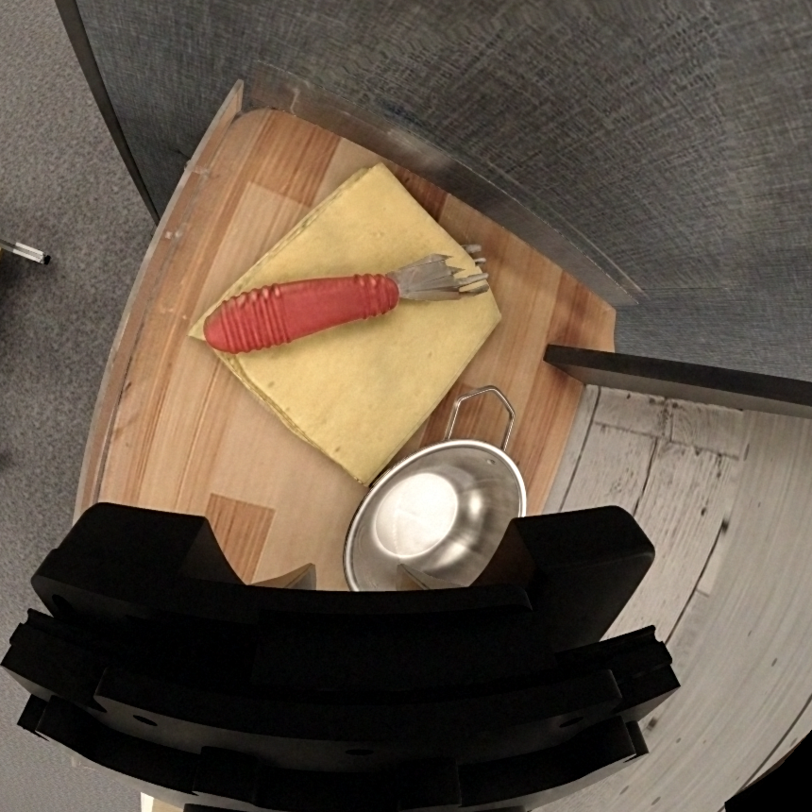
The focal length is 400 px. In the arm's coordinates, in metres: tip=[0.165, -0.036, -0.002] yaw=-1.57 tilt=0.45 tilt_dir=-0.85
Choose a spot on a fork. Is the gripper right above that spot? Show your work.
Fork: pixel (299, 310)
Where the gripper would land: (346, 558)
Offset right in the image ≈ -0.016 m
Offset up in the image ≈ 0.102 m
Image right, in the arm's axes = (cos(yaw), sin(yaw)) = (cos(-1.57), sin(-1.57)) = (0.001, -1.000)
Image up, in the arm's axes = (-sin(yaw), cos(yaw)) = (1.000, 0.001)
Move = offset right × image right + offset up × image up = -0.016 × (0.001, -1.000) + 0.102 × (1.000, 0.001) = (0.102, 0.016) m
Target = tip + move = (0.165, -0.036) + (0.102, 0.016) = (0.267, -0.020) m
Distance to move = √(0.102² + 0.016²) = 0.103 m
Lined up (within 0.02 m)? 0.103 ≥ 0.02, so no
